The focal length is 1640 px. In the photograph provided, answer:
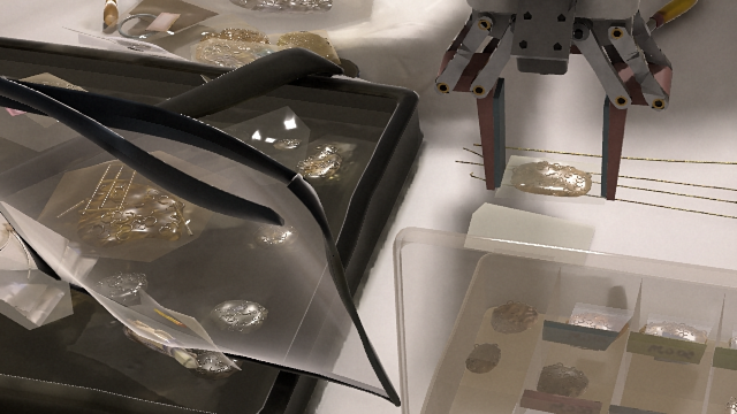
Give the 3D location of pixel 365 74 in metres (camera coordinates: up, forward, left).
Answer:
(0.085, 1.049, 0.002)

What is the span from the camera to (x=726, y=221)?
0.91m

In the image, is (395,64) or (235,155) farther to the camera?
(395,64)

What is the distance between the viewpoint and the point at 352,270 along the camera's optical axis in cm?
87.6

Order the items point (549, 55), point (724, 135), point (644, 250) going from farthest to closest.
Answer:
point (724, 135), point (644, 250), point (549, 55)

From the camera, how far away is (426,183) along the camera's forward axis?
0.96m

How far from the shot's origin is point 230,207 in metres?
0.63

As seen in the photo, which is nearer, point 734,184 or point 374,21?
point 734,184

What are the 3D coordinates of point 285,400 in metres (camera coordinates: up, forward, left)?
(-0.093, 0.782, 0.040)

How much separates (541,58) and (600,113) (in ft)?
0.81

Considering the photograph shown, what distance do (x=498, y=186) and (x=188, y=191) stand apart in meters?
0.27

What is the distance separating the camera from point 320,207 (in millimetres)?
646

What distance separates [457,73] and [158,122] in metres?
0.20

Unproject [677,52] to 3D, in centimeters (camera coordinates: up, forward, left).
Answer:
(9.9, 104.7, -19.8)

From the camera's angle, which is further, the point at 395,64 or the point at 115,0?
the point at 115,0

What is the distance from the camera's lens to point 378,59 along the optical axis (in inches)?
41.79

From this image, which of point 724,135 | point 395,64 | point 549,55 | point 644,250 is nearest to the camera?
point 549,55

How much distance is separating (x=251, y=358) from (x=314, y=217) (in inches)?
6.89

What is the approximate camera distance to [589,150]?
3.191 ft

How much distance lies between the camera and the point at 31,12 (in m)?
1.13

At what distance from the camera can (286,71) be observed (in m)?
0.98

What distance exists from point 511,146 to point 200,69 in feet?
0.65

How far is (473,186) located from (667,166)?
114mm
